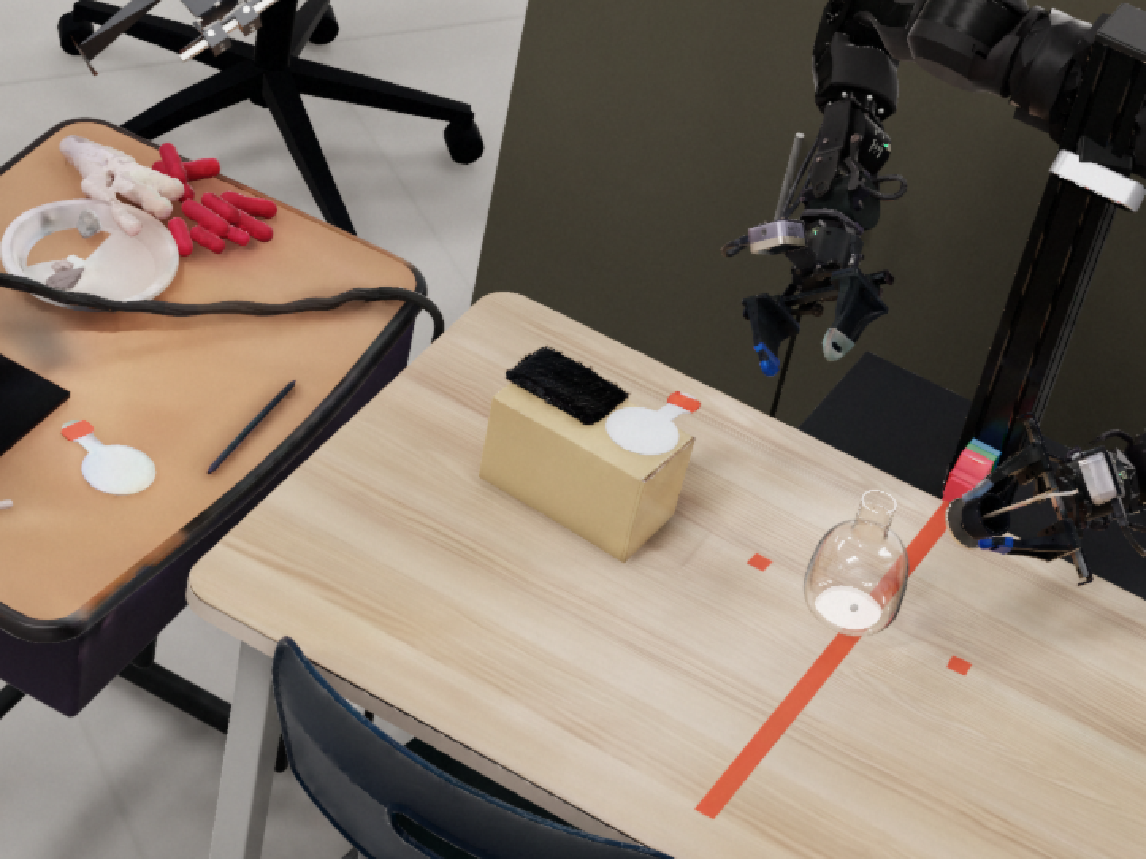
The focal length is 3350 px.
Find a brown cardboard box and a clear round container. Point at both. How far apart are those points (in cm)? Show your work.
Brown cardboard box: pixel (584, 465), depth: about 321.4 cm
Clear round container: pixel (847, 572), depth: about 315.0 cm
Offset across the image: about 26.2 cm
Depth offset = 321.4 - 315.0 = 6.4 cm
Total distance = sqrt(offset across the image^2 + depth offset^2) = sqrt(26.2^2 + 6.4^2) = 27.0 cm
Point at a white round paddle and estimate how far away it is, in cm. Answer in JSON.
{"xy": [636, 431], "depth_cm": 323.2}
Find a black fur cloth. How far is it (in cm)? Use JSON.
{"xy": [584, 403], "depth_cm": 324.7}
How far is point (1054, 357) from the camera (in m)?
3.299
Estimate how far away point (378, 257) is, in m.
3.556
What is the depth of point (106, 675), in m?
3.205
